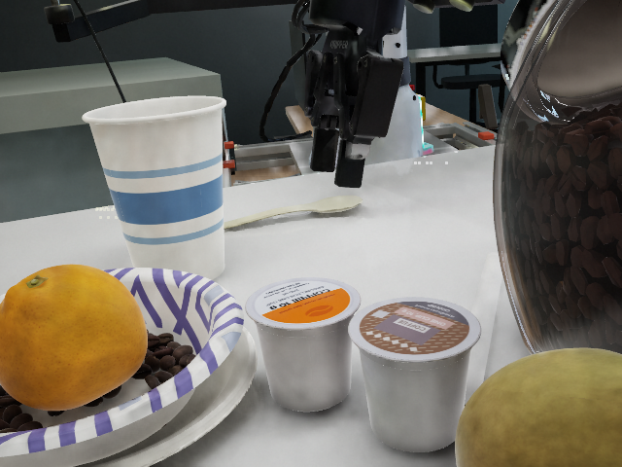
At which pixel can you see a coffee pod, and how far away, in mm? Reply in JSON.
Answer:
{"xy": [301, 333], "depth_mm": 245}

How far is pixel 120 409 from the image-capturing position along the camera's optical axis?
0.703 feet

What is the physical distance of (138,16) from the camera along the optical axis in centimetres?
88.2

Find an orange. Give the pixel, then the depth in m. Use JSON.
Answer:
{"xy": [58, 360], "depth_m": 0.244}

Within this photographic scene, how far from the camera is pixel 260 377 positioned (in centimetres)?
29.3

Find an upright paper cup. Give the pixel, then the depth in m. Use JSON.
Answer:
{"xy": [171, 176], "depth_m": 0.364}

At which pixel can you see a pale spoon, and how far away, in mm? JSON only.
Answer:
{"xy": [345, 203], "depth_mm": 538}

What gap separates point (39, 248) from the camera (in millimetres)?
495

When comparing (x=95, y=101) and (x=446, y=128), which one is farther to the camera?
(x=95, y=101)

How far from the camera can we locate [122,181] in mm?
368

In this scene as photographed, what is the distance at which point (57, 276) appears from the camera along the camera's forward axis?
0.255 m

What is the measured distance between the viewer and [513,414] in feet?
0.538

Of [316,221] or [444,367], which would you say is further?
[316,221]

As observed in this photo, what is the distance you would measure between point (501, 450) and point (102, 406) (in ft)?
0.599

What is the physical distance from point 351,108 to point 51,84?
1909 millimetres

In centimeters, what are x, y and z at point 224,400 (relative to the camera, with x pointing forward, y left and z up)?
(25.0, 3.6, -6.8)

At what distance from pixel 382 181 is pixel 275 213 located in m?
0.150

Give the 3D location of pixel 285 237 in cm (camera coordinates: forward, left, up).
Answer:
(47.6, 2.0, -0.3)

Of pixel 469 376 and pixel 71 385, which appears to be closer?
pixel 71 385

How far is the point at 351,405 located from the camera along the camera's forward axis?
0.267 metres

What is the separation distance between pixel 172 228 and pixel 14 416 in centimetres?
14.7
